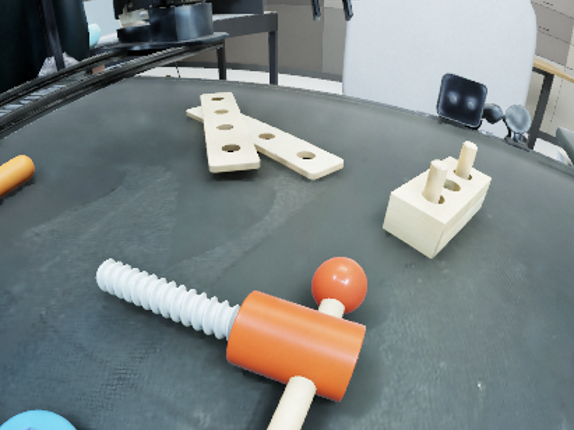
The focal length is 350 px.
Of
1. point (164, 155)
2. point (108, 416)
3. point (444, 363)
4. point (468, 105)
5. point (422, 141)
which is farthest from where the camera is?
point (468, 105)

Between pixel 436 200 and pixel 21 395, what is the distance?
0.18 meters

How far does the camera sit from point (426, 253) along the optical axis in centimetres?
15.4

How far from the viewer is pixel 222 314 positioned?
0.10m

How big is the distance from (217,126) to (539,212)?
23.1cm

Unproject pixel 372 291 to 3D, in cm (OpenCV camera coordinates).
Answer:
(3.5, 2.9, 13.7)

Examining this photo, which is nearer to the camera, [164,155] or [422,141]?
[164,155]

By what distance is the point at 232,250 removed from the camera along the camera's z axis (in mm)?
152

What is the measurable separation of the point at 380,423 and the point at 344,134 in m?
0.21

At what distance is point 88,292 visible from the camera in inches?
4.96

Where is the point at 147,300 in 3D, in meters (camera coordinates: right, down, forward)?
(-0.046, 0.028, 0.107)

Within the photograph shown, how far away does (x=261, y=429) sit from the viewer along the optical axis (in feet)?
0.29

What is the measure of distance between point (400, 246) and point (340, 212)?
0.117 ft

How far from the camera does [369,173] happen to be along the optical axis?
0.709 ft

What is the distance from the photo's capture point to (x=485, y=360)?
110 mm

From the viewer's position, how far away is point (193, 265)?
0.14m

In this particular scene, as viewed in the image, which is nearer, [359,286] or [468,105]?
[359,286]
